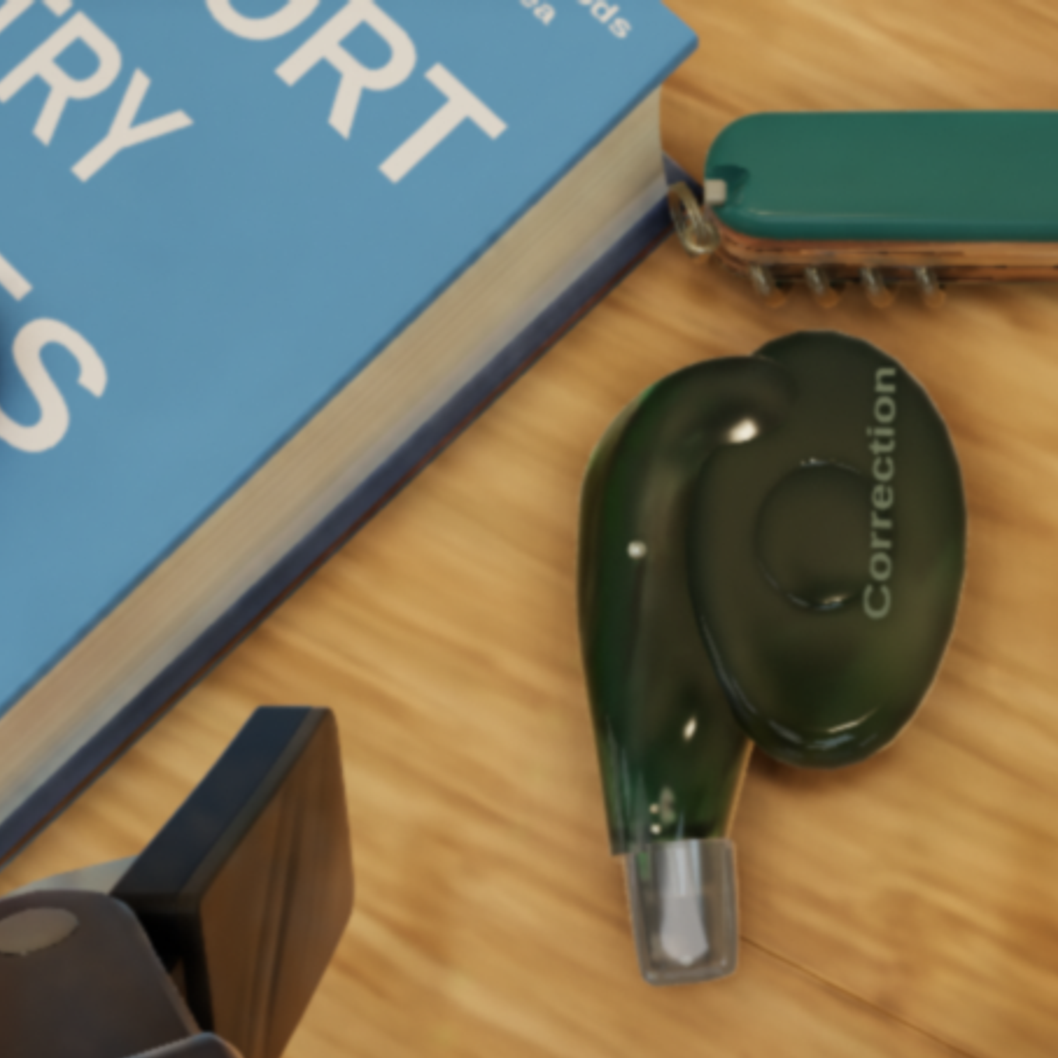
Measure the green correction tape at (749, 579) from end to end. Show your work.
Real size ≈ 5.5 cm
Endpoints: (739, 354), (802, 768)
Size in the image = √((802 − 739)² + (768 − 354)²) = 419 px
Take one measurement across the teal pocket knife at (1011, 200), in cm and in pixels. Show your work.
Real size ≈ 2.4 cm
Endpoints: (1011, 110), (1011, 283)
Size in the image = 283 − 110 = 173 px
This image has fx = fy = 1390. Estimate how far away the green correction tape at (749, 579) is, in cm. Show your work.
Distance = focal length × real size ÷ size in the image = 1390 × 5.5 ÷ 419 = 18.2 cm
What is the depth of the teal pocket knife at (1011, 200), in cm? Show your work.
Distance = focal length × real size ÷ size in the image = 1390 × 2.4 ÷ 173 = 19.3 cm
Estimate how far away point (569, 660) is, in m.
0.20
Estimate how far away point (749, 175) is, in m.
0.19
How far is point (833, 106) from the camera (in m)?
0.21
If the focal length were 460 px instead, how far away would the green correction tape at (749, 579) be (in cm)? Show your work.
Distance = focal length × real size ÷ size in the image = 460 × 5.5 ÷ 419 = 6.0 cm
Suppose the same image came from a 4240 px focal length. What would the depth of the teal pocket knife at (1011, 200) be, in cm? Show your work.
Distance = focal length × real size ÷ size in the image = 4240 × 2.4 ÷ 173 = 58.8 cm
